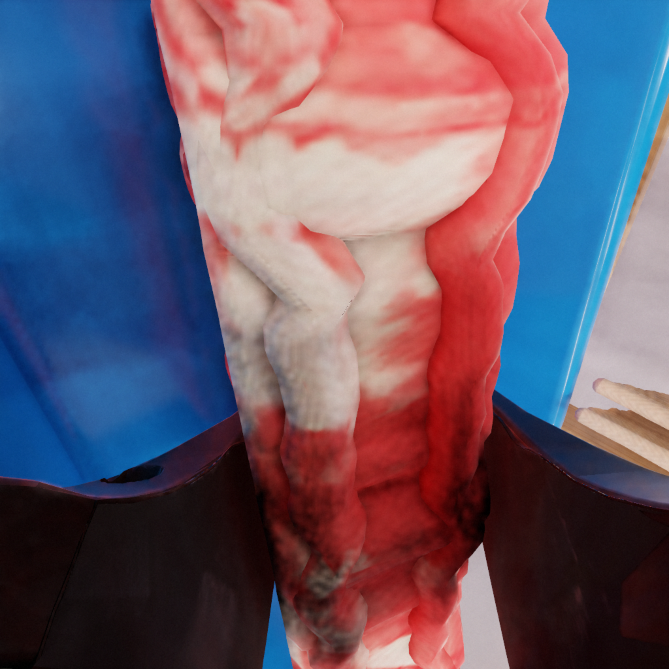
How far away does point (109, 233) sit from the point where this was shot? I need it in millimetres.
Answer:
198
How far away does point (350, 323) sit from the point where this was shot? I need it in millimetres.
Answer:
68
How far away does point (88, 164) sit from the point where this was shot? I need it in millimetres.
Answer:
182
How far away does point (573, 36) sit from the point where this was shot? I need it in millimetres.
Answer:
210
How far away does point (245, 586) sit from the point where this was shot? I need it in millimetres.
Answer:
96
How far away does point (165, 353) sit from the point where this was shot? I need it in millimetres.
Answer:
240
